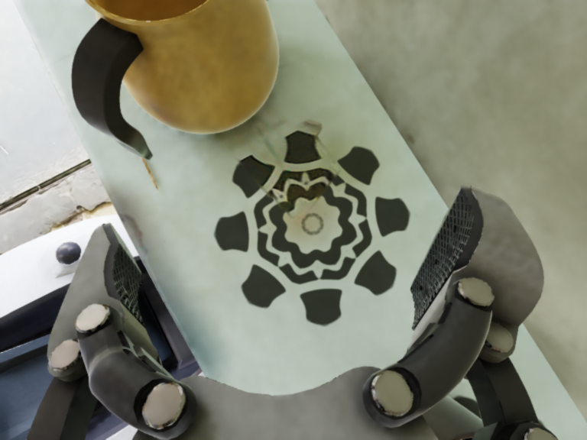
**Estimate the distance that separates the mustard-orange jug at pixel (x=201, y=71) and point (x=52, y=178).**
Looks like 115.9 cm.

**The mustard-orange jug at pixel (x=201, y=71) vs point (x=112, y=347): is the first one nearer the camera? Answer yes or no.**
no

**Distance, point (x=112, y=347) to point (x=451, y=105)?**
Approximately 23.1 cm.

**Which has the larger distance to the camera, point (x=52, y=178) or point (x=451, y=105)?**
I'd go with point (x=52, y=178).

